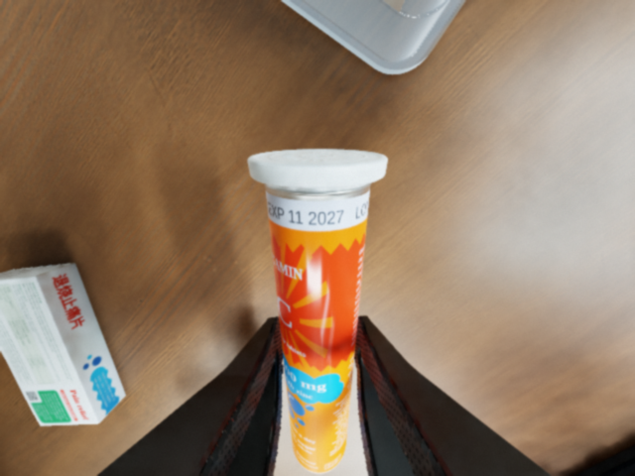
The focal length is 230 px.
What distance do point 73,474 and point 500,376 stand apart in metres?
0.404

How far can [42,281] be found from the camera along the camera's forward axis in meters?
0.150

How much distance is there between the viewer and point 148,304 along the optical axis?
0.176m

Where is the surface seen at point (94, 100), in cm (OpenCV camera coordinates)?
(-13.7, -8.5, 14.2)

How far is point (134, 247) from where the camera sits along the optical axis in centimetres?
16.5

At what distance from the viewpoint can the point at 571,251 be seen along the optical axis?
5.91 inches

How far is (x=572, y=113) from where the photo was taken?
0.131m

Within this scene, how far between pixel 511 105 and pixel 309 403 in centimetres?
18.3

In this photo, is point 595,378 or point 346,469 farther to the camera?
point 346,469

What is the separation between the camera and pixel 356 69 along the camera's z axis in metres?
0.131

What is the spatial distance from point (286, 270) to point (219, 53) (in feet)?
0.470

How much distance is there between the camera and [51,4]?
13.1 centimetres

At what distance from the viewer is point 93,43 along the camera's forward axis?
13.5 centimetres

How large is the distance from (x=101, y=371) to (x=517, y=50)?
35.0cm

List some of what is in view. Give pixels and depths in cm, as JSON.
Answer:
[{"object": "orange tube", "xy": [317, 244], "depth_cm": 5.4}, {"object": "white box", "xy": [63, 341], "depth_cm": 15.9}]

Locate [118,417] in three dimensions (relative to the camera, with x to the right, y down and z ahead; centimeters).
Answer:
(-17.8, 16.1, 20.7)

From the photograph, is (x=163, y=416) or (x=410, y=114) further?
(x=163, y=416)

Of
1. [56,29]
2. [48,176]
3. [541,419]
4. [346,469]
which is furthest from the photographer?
[346,469]
